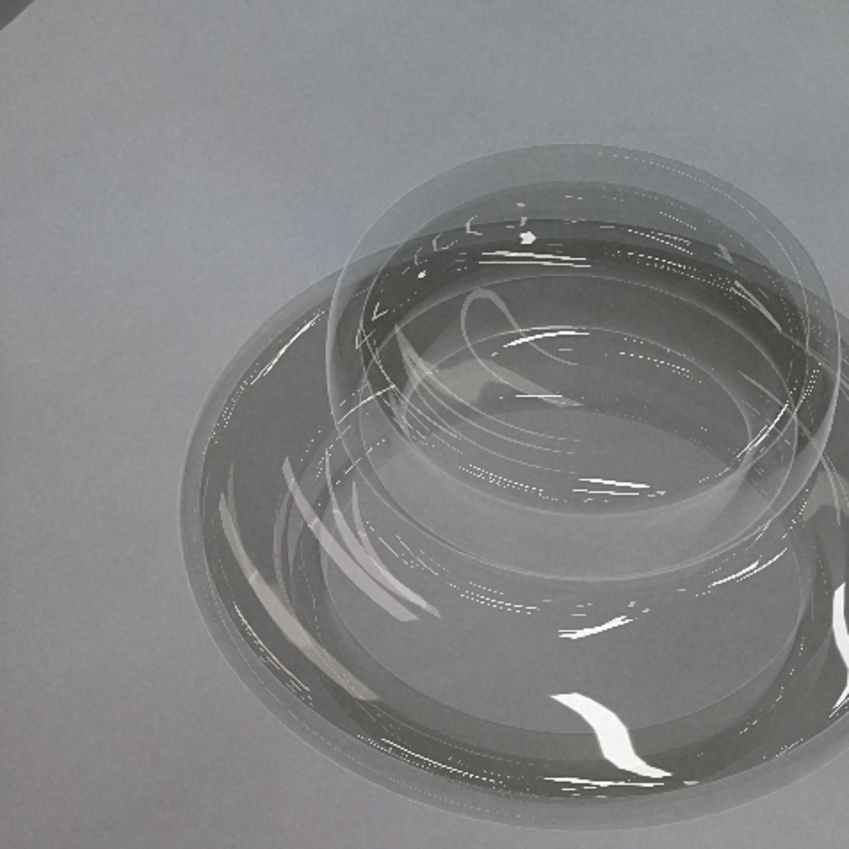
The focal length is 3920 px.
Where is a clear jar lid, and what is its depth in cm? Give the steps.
Location: (447, 597)
Endpoints: (341, 266), (807, 775)
Apparent span = √((807 − 341)² + (775 − 266)²) = 690 px
Physical span ≈ 8.2 cm
Distance from the camera = focal length × physical span ÷ apparent span = 3920 × 8.2 ÷ 690 = 46.6 cm
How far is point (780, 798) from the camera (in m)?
0.48
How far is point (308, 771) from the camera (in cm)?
48.2
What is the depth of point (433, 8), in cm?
57.8
